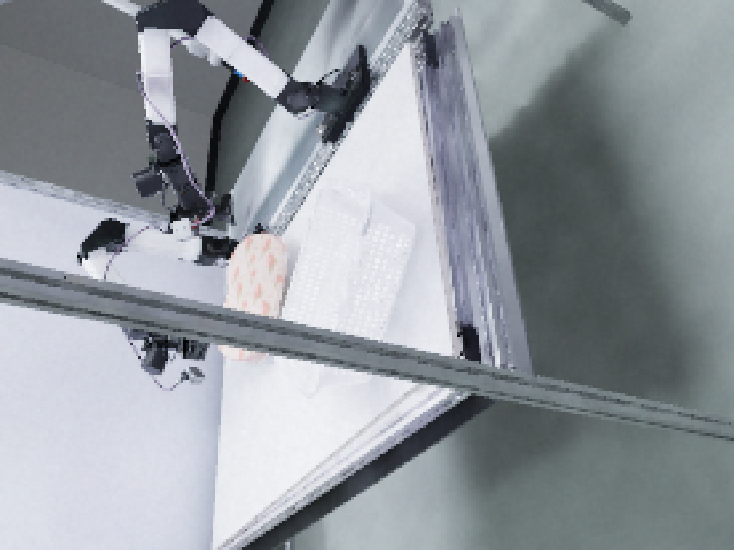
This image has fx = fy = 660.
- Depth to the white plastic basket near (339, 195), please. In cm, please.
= 122.4
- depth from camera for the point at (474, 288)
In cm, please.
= 96.4
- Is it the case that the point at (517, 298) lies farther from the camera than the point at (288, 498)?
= no
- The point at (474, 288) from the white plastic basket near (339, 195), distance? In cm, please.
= 37.1
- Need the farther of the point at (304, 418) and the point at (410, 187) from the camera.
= point at (304, 418)
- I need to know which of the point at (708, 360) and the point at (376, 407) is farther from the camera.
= point at (708, 360)
